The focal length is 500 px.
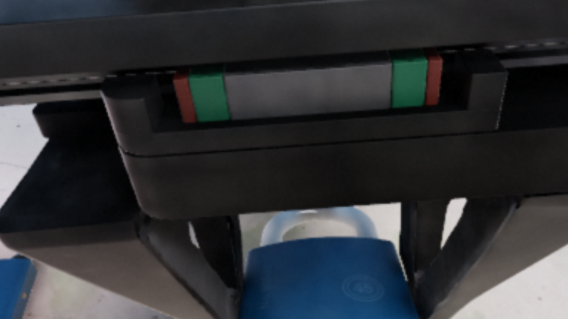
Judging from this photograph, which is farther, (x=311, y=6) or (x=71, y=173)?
(x=71, y=173)

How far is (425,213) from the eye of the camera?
125 millimetres

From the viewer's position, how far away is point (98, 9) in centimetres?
5.4

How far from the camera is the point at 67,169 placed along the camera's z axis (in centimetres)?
8.1

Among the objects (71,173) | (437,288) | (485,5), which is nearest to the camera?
(485,5)

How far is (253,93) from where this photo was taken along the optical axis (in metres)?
0.06

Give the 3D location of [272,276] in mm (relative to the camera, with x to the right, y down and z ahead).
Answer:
(-3, 32, 135)

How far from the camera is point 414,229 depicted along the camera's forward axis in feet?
0.41

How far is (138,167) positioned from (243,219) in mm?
164

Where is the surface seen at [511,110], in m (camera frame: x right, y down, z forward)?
(0.029, -0.006, 0.062)

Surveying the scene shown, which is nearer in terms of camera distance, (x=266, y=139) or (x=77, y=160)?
(x=266, y=139)

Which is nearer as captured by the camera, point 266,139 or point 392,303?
point 266,139

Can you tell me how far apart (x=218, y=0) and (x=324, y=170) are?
0.02m

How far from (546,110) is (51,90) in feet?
0.20

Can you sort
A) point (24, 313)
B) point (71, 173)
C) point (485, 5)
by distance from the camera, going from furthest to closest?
point (24, 313), point (71, 173), point (485, 5)

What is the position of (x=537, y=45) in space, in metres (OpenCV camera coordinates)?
(0.031, -0.014, 0.060)

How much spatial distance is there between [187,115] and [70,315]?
0.16 m

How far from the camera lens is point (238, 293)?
0.13 meters

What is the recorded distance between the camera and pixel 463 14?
0.05 m

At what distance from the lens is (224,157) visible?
6.1 centimetres

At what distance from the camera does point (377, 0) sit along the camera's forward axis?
0.05m

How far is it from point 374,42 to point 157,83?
2.7 cm
